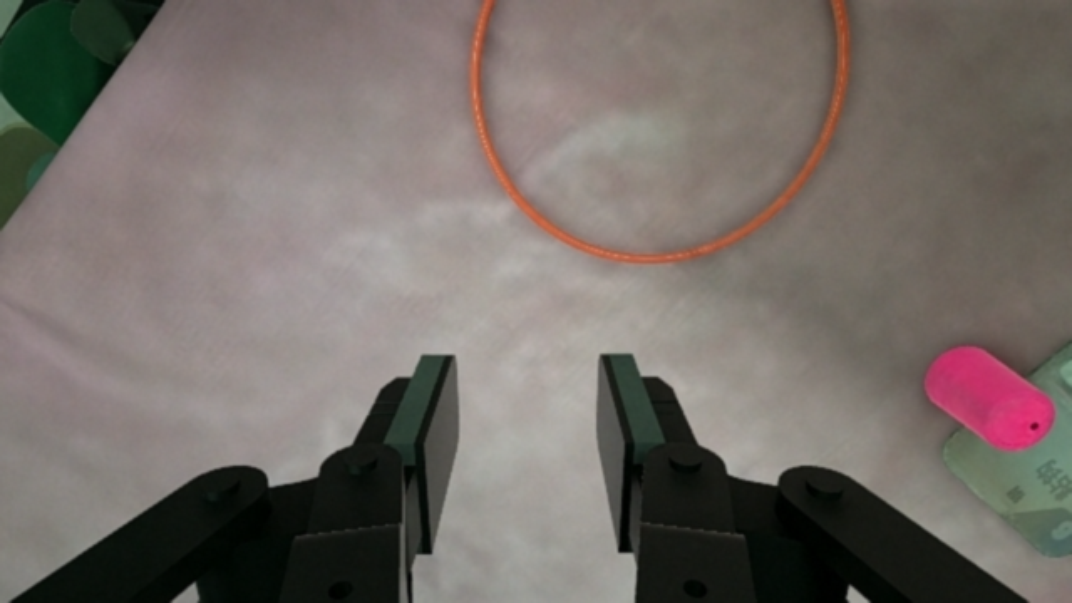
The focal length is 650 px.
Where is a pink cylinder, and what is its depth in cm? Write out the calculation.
Location: (1007, 424)
Edge pixels: (968, 428), (1010, 370)
Apparent size = sqrt((1010 - 968)**2 + (428 - 370)**2) = 72 px
Actual size ~ 2.9 cm
Depth = focal length * actual size / apparent size = 650 * 2.9 / 72 = 26.2 cm
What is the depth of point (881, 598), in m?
0.076
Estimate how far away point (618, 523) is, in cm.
11.1
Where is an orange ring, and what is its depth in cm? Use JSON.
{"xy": [478, 116], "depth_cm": 25.2}
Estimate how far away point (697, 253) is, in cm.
27.1
